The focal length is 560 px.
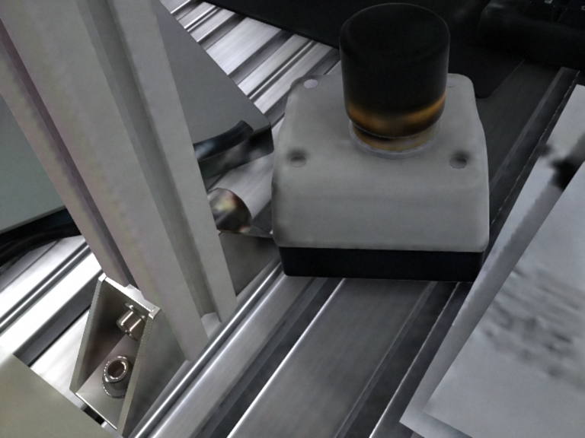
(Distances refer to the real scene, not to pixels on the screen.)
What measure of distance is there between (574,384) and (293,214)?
10.6 centimetres

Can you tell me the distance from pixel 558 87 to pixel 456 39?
0.062 m

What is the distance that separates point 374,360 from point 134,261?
0.093 meters

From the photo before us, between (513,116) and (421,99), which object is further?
(513,116)

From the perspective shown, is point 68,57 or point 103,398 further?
point 103,398

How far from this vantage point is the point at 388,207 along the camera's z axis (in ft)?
0.637

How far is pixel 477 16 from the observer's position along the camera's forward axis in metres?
0.338

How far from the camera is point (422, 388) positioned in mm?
179

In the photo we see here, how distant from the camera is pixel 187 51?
312 mm

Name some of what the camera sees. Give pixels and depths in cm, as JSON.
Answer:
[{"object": "stop switch", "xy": [410, 144], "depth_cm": 19.3}]

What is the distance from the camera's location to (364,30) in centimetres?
17.8

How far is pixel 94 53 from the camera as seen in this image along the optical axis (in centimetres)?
11.8

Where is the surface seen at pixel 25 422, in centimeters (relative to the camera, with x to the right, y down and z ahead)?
(-9.3, 7.1, 19.5)

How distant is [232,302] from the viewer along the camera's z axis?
216 mm

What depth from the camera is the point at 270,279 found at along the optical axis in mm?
230

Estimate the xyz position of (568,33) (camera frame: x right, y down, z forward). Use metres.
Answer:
(0.142, -0.095, 0.288)

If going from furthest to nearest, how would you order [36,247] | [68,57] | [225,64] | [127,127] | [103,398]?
[225,64] → [36,247] → [103,398] → [127,127] → [68,57]

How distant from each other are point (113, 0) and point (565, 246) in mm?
173
